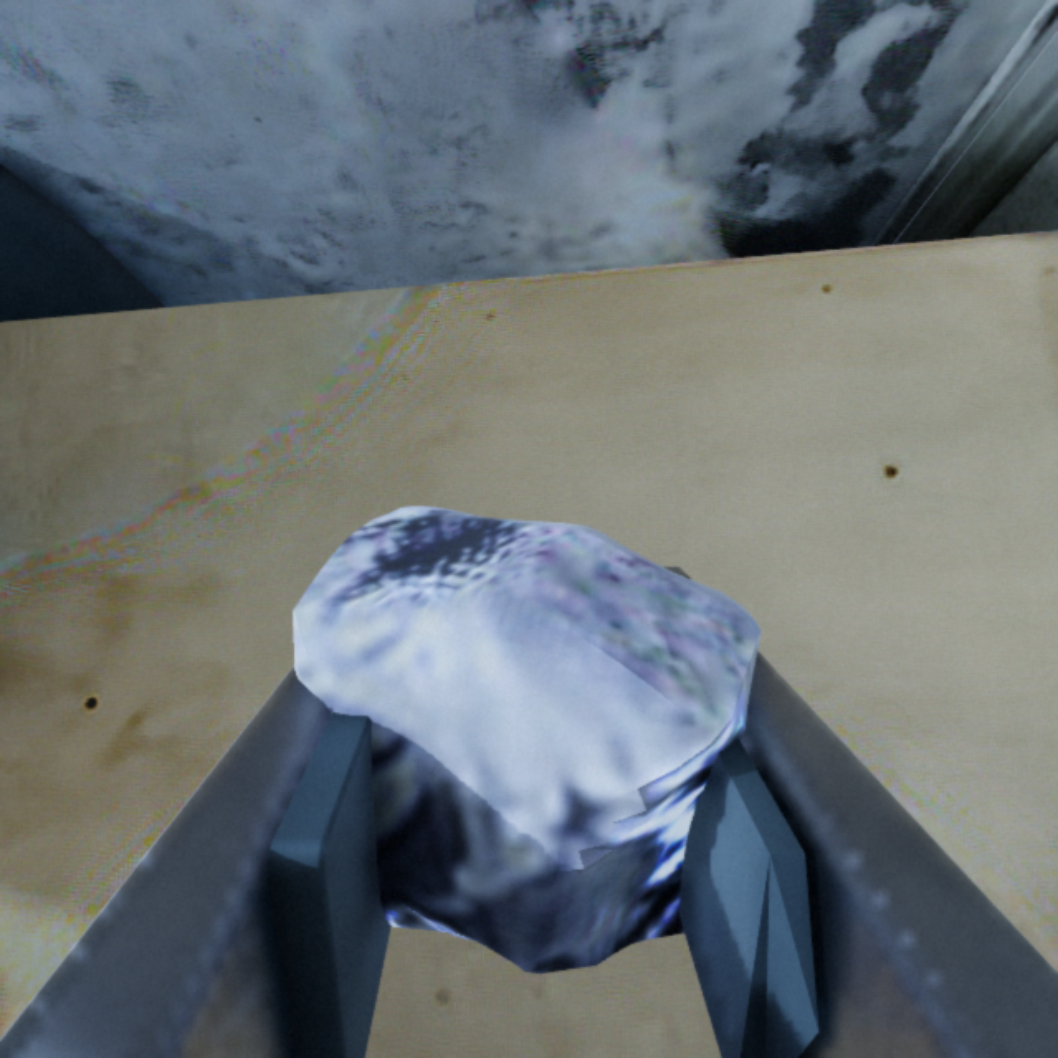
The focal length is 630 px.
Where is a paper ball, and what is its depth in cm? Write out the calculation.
Position in the image: (559, 691)
Opposite edges: (295, 670), (702, 792)
Size in the image = √((702 − 295)² + (792 − 670)²) = 425 px
True size ≈ 3.1 cm
Depth = focal length × true size ÷ size in the image = 630 × 3.1 ÷ 425 = 4.6 cm
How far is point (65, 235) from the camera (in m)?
0.413
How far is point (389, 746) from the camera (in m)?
0.046
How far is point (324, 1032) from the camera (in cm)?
3.8
